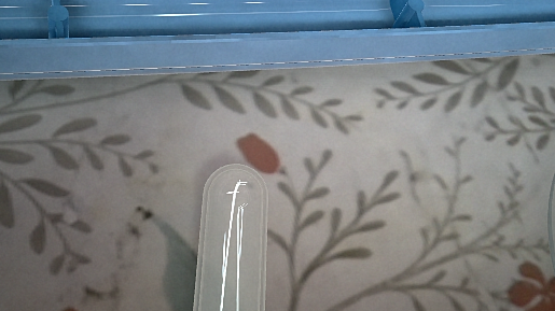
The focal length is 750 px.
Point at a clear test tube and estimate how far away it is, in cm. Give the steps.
Position in the image: (223, 235)
Opposite edges: (197, 262), (265, 264)
Span in pixels = √((265 − 197)² + (264 − 262)²) = 68 px
True span ≈ 1.2 cm
Distance from the camera = focal length × true span ÷ span in pixels = 750 × 1.2 ÷ 68 = 13.2 cm
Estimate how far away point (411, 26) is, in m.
0.17
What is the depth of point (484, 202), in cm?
15.8
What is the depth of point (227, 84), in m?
0.15
